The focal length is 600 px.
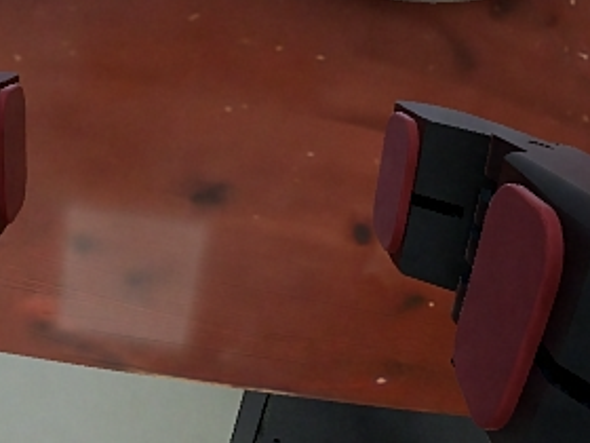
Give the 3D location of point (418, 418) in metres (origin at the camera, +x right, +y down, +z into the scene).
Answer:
(0.176, 0.262, 0.778)

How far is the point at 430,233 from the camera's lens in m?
0.140

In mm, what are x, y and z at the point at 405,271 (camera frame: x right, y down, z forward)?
(27, 12, 145)

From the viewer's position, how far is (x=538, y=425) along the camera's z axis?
0.233 feet

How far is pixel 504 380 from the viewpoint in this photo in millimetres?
78

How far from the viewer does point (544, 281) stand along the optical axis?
0.072 m

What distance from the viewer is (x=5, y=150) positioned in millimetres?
126

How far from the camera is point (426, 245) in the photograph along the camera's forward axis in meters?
0.141

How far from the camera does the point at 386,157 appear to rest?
0.162 meters

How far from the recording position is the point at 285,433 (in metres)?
0.754

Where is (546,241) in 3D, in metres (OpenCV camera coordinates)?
(0.032, 0.002, 0.073)

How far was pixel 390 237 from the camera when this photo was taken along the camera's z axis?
14.8cm

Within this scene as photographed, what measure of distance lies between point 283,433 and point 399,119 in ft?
2.217
